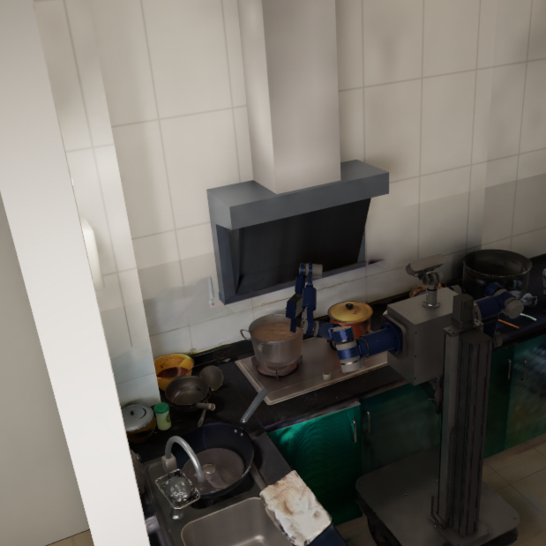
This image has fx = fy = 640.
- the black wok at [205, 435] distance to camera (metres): 2.56
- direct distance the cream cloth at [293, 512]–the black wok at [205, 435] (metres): 0.52
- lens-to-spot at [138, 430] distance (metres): 2.57
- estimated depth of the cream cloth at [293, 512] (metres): 2.22
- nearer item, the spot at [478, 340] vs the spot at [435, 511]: spot at [478, 340]
